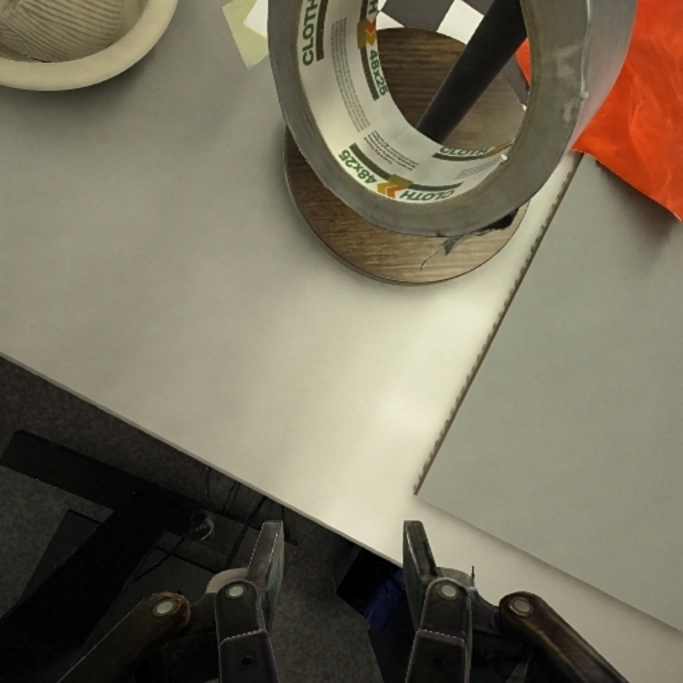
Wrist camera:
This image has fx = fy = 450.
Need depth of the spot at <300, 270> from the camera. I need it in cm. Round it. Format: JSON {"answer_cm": 30}
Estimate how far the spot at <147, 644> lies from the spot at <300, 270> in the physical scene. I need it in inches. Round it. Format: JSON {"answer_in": 9}
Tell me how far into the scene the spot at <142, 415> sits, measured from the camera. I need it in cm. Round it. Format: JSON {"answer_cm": 28}
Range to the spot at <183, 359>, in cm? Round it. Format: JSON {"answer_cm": 29}
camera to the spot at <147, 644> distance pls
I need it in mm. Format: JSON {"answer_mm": 111}
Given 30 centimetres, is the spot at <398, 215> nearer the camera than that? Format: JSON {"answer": true}
